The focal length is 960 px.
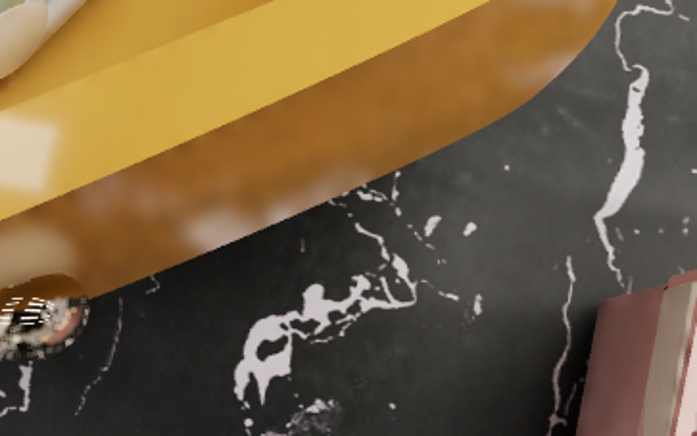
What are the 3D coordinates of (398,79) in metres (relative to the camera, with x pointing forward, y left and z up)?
(0.140, -0.007, 0.020)

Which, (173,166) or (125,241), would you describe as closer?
(173,166)

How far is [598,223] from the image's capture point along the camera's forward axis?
299 mm

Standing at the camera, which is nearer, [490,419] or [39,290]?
[39,290]

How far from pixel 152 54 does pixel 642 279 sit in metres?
0.207

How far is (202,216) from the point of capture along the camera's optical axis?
17.0 cm

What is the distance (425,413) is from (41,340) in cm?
15.7

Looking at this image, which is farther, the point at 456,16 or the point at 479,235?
the point at 479,235

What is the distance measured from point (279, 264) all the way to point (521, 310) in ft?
0.247

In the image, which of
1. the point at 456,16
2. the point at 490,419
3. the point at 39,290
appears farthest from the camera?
the point at 490,419

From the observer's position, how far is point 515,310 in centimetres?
29.7

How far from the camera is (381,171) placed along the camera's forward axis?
203 millimetres

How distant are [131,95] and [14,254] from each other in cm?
3.6

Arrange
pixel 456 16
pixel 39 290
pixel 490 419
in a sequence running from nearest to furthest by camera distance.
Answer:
pixel 456 16 < pixel 39 290 < pixel 490 419

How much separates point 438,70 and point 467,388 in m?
0.169

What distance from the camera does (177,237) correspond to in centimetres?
17.9

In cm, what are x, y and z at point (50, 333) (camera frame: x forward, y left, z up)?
(16.3, 5.1, -2.0)

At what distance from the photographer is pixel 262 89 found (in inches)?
4.98

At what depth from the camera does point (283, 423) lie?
0.975ft

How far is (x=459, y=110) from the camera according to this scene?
0.177m

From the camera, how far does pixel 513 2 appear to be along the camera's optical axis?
0.131 metres

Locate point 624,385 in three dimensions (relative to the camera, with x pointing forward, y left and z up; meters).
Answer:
(0.238, -0.066, -0.040)

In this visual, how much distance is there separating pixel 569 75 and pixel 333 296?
0.332 feet
